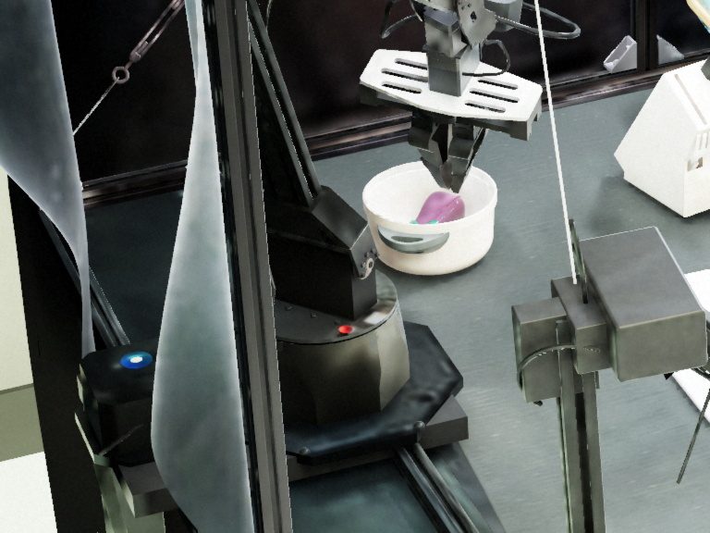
Operator: Based on this photo, what's the distance between the spot at column 145, row 163 and the spot at column 616, row 391 (m)? Round it.
Robot: 0.6
Operator: Based on this photo, what's the distance between the spot at column 153, row 525 and the spot at column 435, row 218 (m)? Round it.
Robot: 0.5
Operator: Based on this photo, what's the distance between the spot at column 514, row 404 and the spot at column 122, row 207 (m)? Round it.
Robot: 0.5
Operator: Would you say the spot at column 435, row 218 lies more than 4 metres from where the camera is?
Robot: no
Operator: The spot at column 508, row 512 is how far from the camera (m)? Round it.
Robot: 2.1
Operator: The spot at column 153, row 525 is further than the spot at column 514, row 404 by how much (m)? Round it.
Robot: 0.5
Operator: Does the gap between the lens and the spot at column 616, row 391 exceed 5 metres?
Robot: no
Operator: Camera-to-spot at column 122, row 207 range (m)? Round it.
Robot: 2.5
